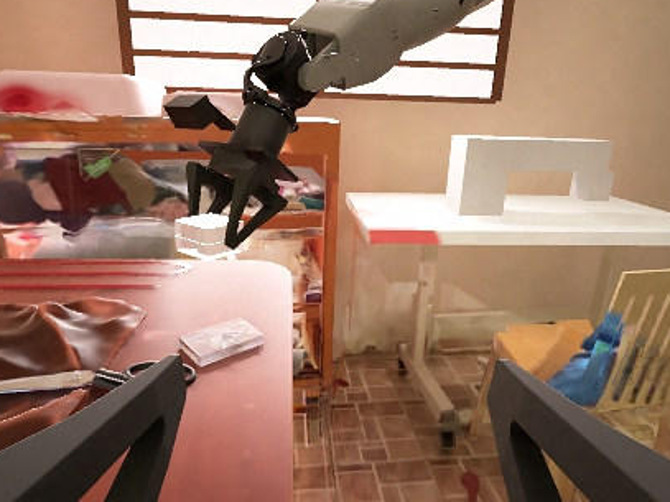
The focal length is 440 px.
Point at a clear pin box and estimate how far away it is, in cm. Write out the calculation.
Position in the image: (249, 338)
Endpoints: (186, 352), (258, 330)
Size in pixels = sqrt((258 - 186)^2 + (352 - 330)^2) = 75 px
Actual size: about 8.0 cm
Depth = focal length * actual size / size in pixels = 440 * 8.0 / 75 = 46.9 cm
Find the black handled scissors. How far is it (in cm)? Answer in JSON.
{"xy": [22, 385], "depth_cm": 39.3}
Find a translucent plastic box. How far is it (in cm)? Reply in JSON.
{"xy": [206, 227], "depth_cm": 43.2}
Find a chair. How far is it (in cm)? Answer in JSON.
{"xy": [660, 283], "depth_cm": 97.0}
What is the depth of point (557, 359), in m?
1.212
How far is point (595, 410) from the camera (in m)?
1.112
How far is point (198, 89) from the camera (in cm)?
164.9
